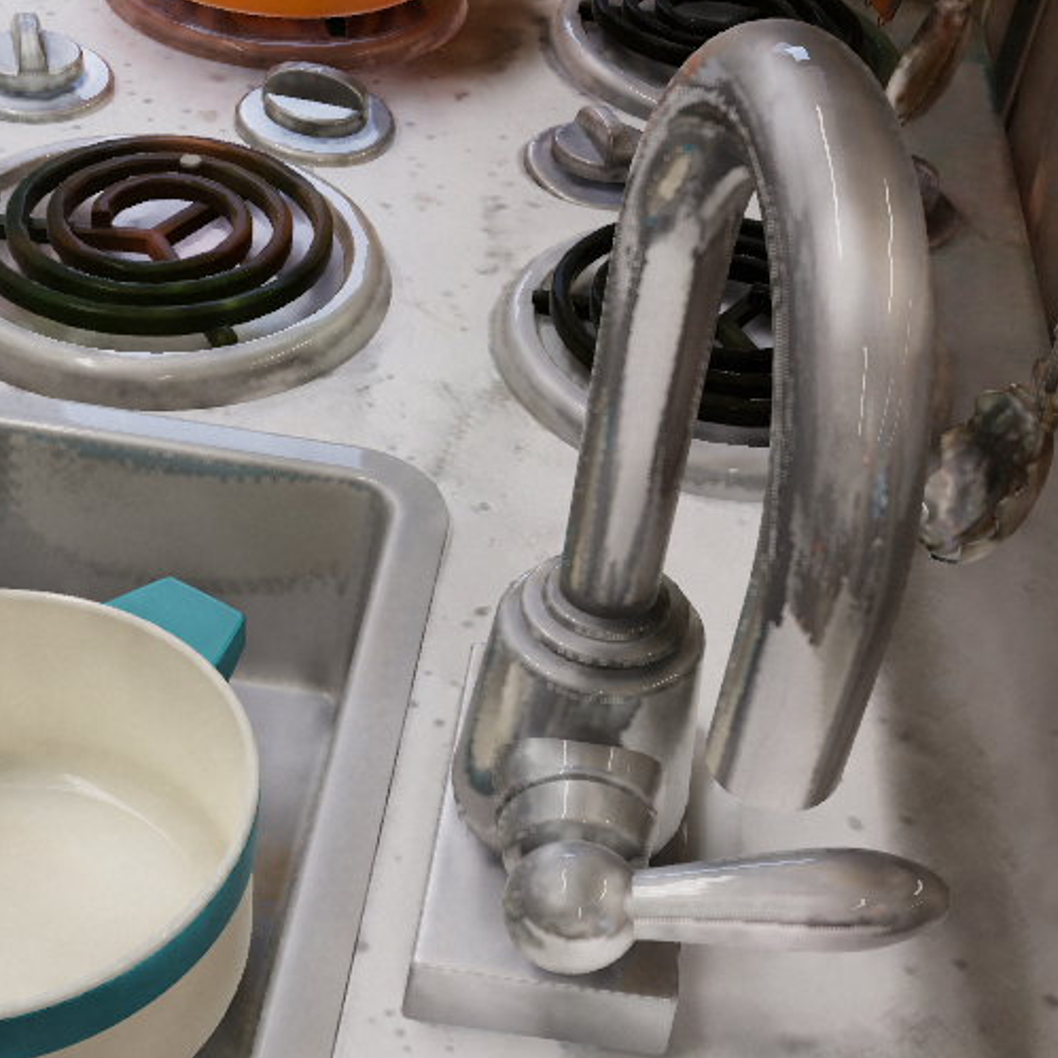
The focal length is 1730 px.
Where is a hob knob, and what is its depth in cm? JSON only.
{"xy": [346, 102], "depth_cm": 56.7}
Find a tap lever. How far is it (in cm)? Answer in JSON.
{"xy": [855, 893], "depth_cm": 29.3}
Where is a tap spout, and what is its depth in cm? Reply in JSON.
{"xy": [726, 121], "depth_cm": 21.3}
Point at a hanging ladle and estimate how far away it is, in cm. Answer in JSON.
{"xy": [1008, 486], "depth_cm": 35.0}
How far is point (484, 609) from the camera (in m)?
0.419
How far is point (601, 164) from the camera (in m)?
0.562
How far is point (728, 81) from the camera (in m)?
0.212
